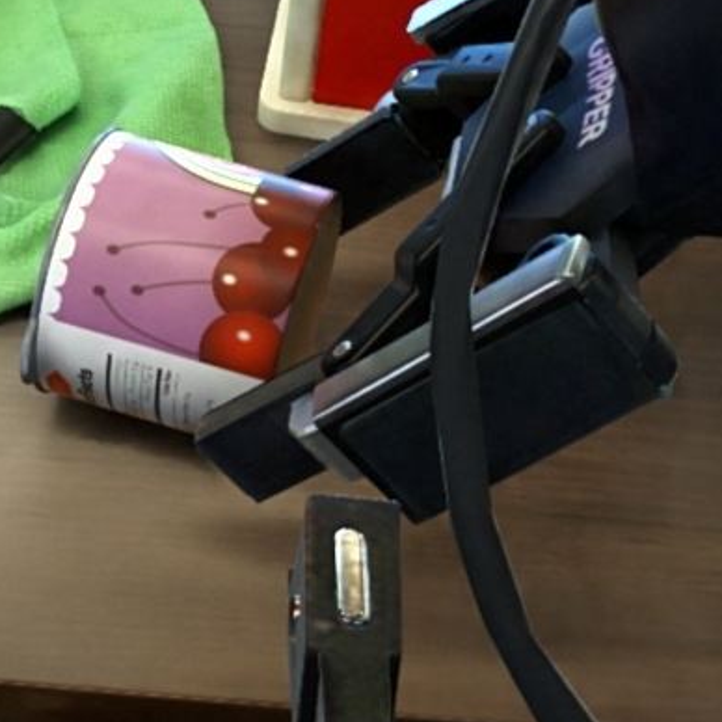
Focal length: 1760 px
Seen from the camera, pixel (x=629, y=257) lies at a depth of 0.33 metres.
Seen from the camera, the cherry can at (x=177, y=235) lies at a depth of 0.39 metres.
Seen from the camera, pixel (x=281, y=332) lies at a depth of 0.38 metres.
